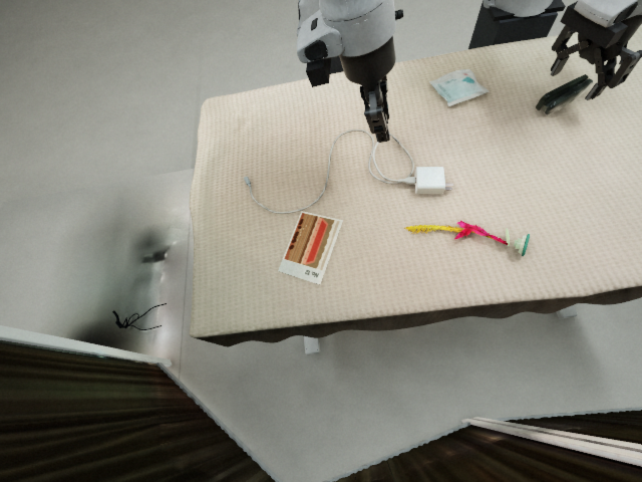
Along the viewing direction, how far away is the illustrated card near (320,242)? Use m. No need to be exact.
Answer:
0.62
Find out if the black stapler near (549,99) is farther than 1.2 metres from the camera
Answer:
no
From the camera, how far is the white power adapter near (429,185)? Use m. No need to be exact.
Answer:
0.62
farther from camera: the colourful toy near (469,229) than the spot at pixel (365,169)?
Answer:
no
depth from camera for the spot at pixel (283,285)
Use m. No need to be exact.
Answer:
0.60
